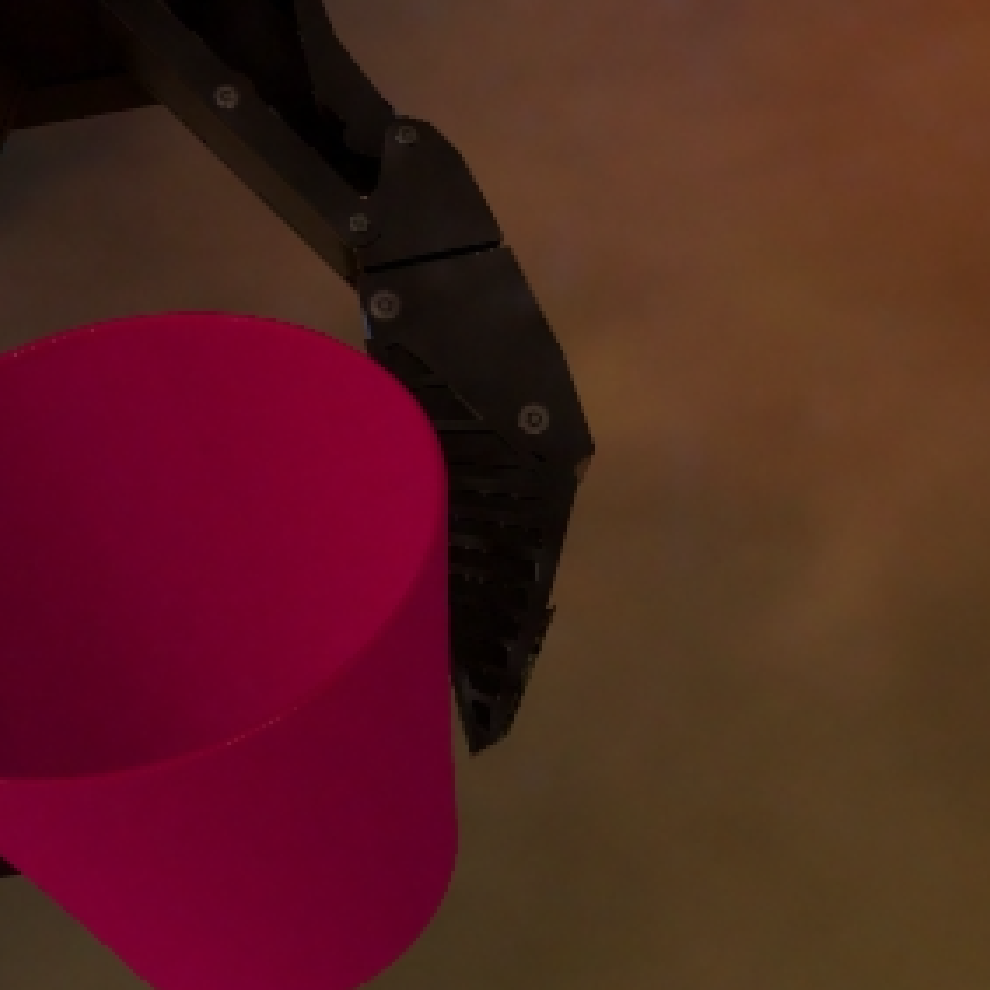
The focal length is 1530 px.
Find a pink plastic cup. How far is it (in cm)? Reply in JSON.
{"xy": [141, 610], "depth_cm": 24.5}
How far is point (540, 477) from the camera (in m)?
0.23
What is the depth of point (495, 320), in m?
0.23
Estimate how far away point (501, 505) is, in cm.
23.3
